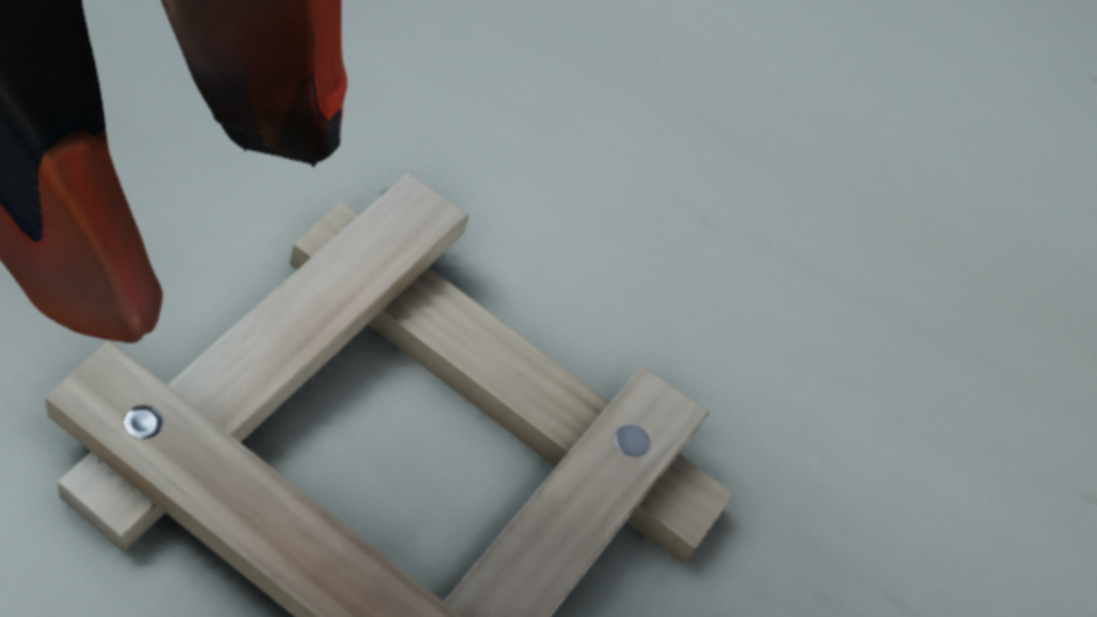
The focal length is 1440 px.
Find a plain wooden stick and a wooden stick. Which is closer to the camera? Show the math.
Plain wooden stick: pixel (309, 339), depth ≈ 29.9 cm
Wooden stick: pixel (347, 603), depth ≈ 26.3 cm
Depths: 26.3 < 29.9
Answer: wooden stick
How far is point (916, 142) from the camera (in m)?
0.39
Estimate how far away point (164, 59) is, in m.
0.35
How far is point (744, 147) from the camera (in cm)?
37.5
